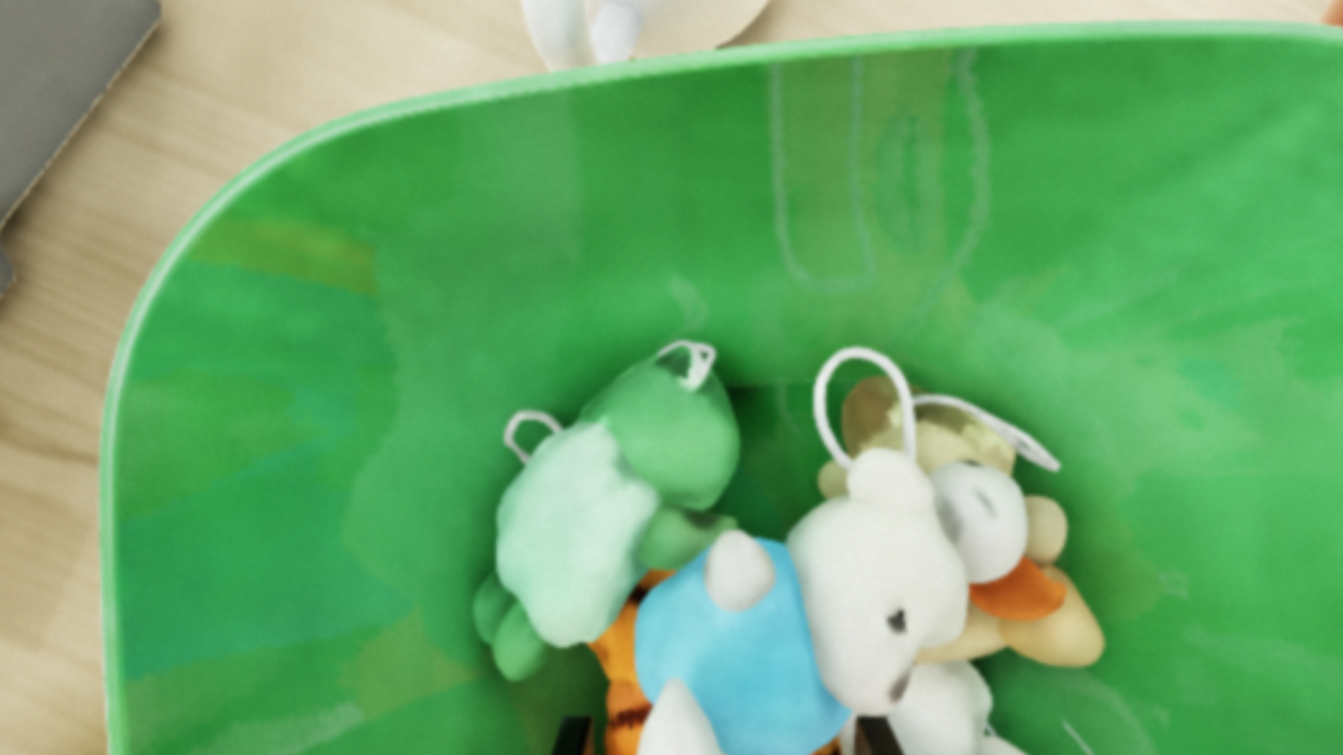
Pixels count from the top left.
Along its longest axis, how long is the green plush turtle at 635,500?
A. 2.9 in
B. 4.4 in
A. 2.9 in

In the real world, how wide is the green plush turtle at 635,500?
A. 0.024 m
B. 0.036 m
B. 0.036 m

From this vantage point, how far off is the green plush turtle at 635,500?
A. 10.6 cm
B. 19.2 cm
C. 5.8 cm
A. 10.6 cm

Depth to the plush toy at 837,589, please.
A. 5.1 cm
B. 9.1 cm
B. 9.1 cm

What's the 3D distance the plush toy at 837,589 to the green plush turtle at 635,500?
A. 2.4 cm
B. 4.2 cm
B. 4.2 cm

